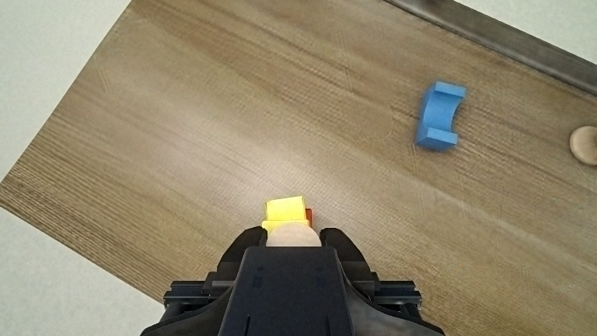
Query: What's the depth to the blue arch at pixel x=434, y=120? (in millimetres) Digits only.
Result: 308
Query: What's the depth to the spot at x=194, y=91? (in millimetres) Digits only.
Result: 327
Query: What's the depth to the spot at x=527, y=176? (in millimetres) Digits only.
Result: 310
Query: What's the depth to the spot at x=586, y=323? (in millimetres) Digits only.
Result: 284
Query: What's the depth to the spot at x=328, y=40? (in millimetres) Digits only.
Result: 338
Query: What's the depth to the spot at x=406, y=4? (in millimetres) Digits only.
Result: 342
